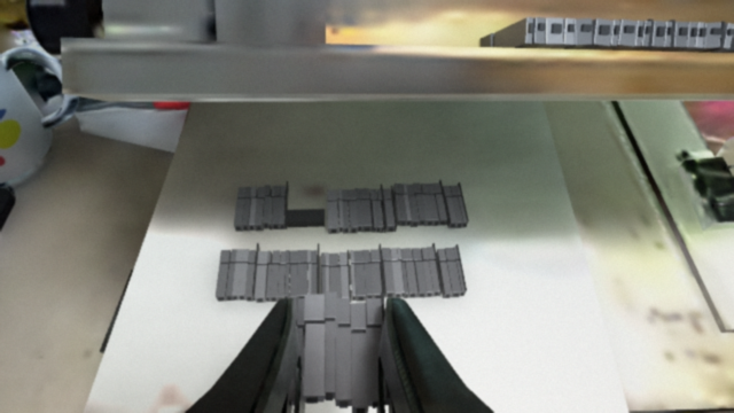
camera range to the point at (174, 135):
39.8 cm
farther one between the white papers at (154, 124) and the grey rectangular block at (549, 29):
the white papers
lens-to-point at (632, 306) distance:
21.8 cm
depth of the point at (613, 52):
10.7 cm
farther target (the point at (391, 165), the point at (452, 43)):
the point at (391, 165)
